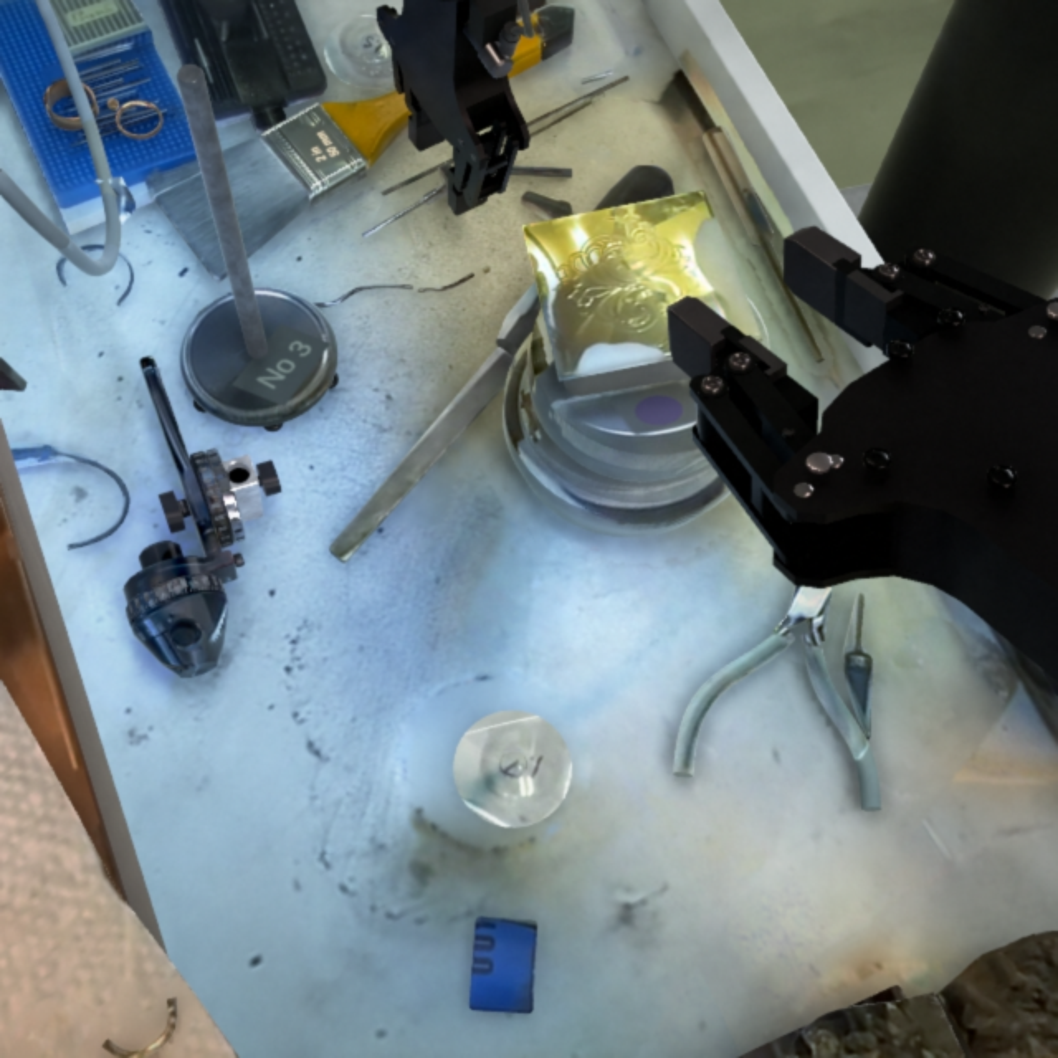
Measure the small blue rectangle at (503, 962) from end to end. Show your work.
Actual size ≈ 3.6 cm
Edge pixels: (500, 1011), (506, 917)
Size in the image = √((506 - 500)² + (1011 - 917)²) = 94 px
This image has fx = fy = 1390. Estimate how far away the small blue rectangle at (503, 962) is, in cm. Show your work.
Distance = focal length · actual size / size in the image = 1390 · 3.6 / 94 = 53.2 cm
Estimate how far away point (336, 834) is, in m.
0.570
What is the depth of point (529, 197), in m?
0.694
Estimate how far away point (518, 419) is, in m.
0.605
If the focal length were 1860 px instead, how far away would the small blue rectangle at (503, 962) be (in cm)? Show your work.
Distance = focal length · actual size / size in the image = 1860 · 3.6 / 94 = 71.2 cm
